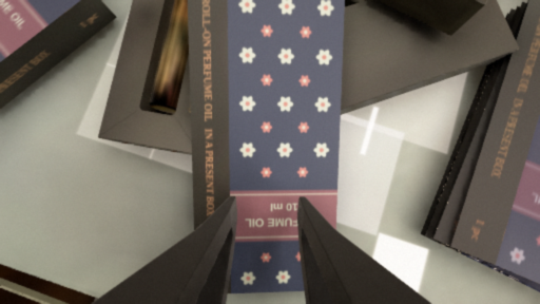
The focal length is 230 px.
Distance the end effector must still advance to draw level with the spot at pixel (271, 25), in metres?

0.047 metres along the approach axis.

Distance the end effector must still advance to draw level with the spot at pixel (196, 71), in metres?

0.039 metres along the approach axis.

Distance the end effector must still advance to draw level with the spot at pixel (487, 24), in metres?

0.071 metres along the approach axis.

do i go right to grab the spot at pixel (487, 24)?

yep

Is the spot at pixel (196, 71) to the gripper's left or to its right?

Going by the photo, left.

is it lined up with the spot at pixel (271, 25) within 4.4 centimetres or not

nope

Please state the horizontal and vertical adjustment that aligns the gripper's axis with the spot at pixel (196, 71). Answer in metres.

Go 0.037 metres to the left and 0.057 metres up.

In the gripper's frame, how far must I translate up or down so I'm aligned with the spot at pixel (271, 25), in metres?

The up/down offset of the spot at pixel (271, 25) from the tool axis, in the gripper's own frame, is 0.078 metres up.

